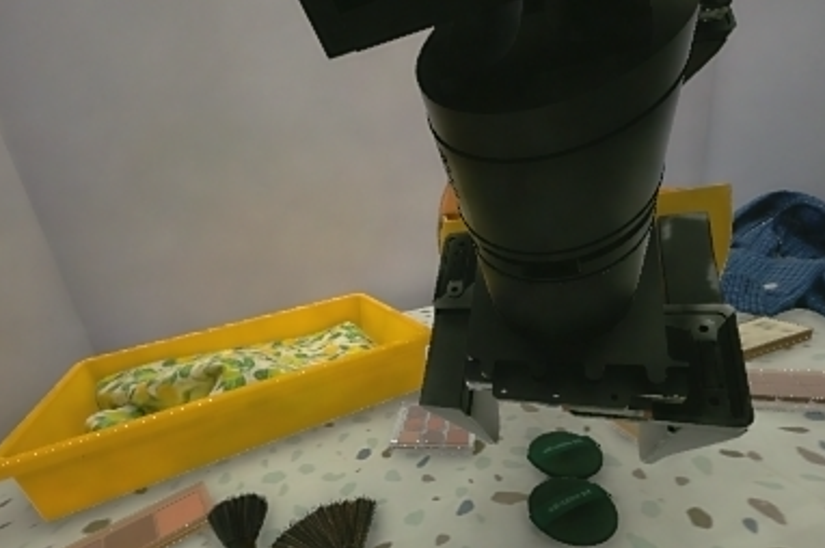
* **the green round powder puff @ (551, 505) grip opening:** 2 inches.
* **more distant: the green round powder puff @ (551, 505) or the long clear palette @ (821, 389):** The long clear palette.
